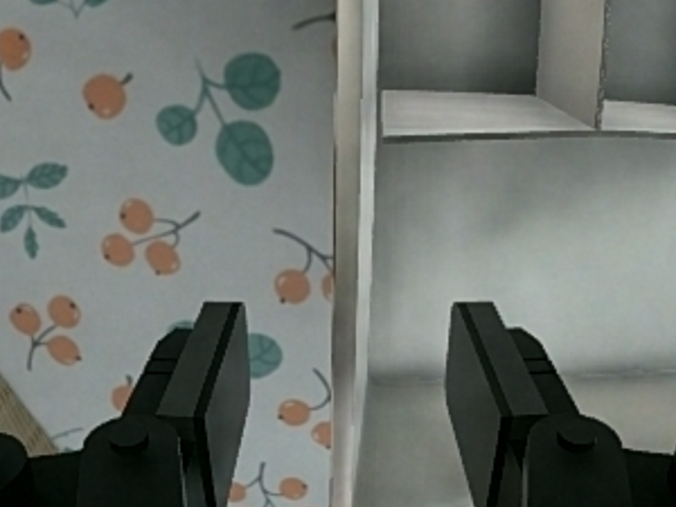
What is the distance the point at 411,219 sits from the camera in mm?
160

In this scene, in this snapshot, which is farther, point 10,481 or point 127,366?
point 127,366

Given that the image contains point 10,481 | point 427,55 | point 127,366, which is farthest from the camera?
point 127,366

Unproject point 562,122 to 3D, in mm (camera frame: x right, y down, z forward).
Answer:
(42, -24, 118)

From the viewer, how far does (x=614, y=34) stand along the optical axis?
0.468ft

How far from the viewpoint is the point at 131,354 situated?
0.40 metres

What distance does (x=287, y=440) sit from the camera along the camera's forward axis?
42.2 cm

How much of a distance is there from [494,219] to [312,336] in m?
0.24

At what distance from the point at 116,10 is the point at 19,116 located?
8.3 cm

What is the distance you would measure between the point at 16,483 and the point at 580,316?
0.477 ft

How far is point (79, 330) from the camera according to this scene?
1.281ft

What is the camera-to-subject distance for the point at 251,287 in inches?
14.94

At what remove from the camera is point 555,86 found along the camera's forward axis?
0.13 m

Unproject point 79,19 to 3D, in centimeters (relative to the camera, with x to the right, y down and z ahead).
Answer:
(-13.7, -12.3, 31.9)

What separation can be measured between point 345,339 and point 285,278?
26.7 cm

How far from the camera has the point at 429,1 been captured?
0.460ft

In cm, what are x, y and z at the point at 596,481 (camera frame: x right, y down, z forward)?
(2.9, 2.6, 6.9)

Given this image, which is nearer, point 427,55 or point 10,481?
point 10,481

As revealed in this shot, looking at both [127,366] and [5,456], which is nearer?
[5,456]

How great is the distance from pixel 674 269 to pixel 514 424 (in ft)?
0.36

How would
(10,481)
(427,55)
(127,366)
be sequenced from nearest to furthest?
1. (10,481)
2. (427,55)
3. (127,366)

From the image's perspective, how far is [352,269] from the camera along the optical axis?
0.353 ft
